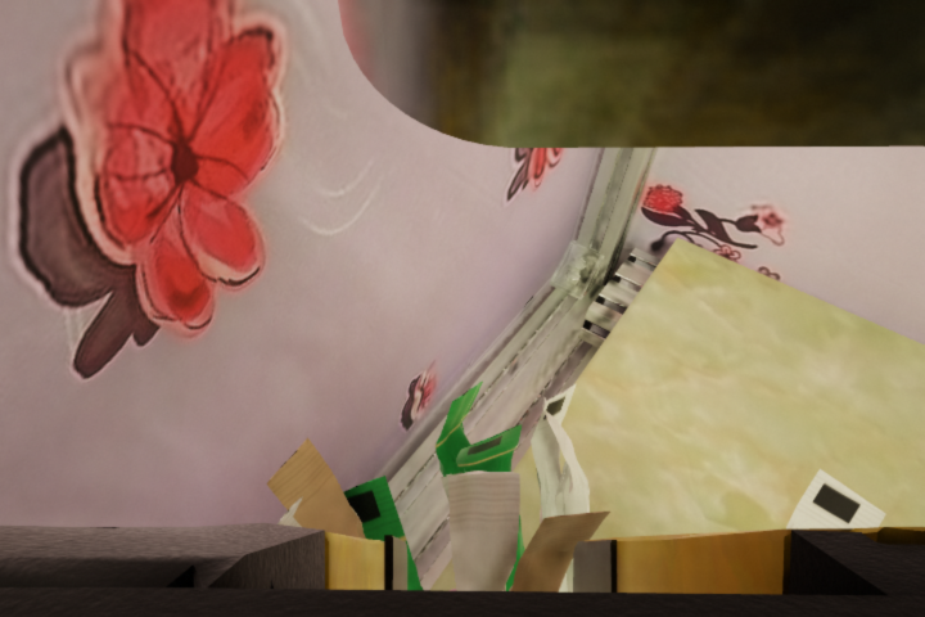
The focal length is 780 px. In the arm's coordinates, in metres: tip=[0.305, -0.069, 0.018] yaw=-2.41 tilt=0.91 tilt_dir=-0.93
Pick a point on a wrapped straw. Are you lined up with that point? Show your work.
Wrapped straw: pixel (483, 546)
Spot straight below the gripper: below the picture
Offset right in the picture ≈ 0.003 m
Offset up in the picture ≈ 0.015 m
Picture right, in the arm's axes = (cos(yaw), sin(yaw)) = (cos(-2.41), sin(-2.41)) = (-0.744, -0.668)
Picture up, in the arm's axes = (-sin(yaw), cos(yaw)) = (0.668, -0.744)
Move = offset right × picture right + offset up × picture up = 0.003 × (-0.744, -0.668) + 0.015 × (0.668, -0.744) = (0.008, -0.013) m
New position = tip + move = (0.305, -0.069) + (0.008, -0.013) = (0.313, -0.082) m
Distance to move = √(0.008² + (-0.013)²) = 0.015 m
Lined up (within 0.02 m)? 0.015 < 0.02, so yes
